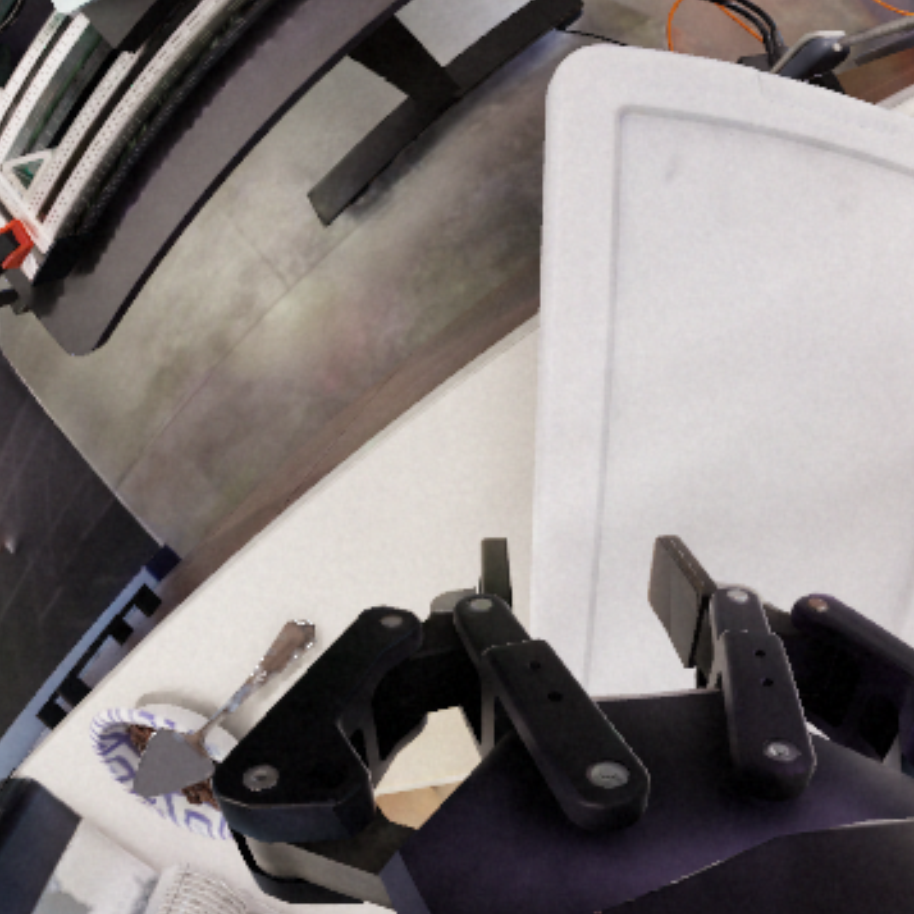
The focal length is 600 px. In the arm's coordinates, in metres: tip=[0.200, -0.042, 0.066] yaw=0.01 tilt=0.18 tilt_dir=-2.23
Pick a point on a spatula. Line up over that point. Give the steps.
Spatula: at (170, 769)
Where the gripper would land: (571, 499)
Offset right in the picture: about -0.248 m
Offset up in the picture: about -0.220 m
Picture right, in the arm's axes = (cos(yaw), sin(yaw)) = (cos(0.01), sin(0.01)) = (1.000, 0.010)
Picture up, in the arm's axes = (-sin(yaw), cos(yaw)) = (-0.010, 1.000)
Move = offset right * picture right + offset up * picture up = -0.248 * (1.000, 0.010) + (-0.220) * (-0.010, 1.000) = (-0.246, -0.222) m
Target = tip + move = (0.200, -0.042) + (-0.246, -0.222) = (-0.046, -0.264) m
Distance to move = sqrt((-0.246)^2 + (-0.222)^2) = 0.331 m
Lined up before the move (within 0.02 m)? 0.331 >= 0.02, so no
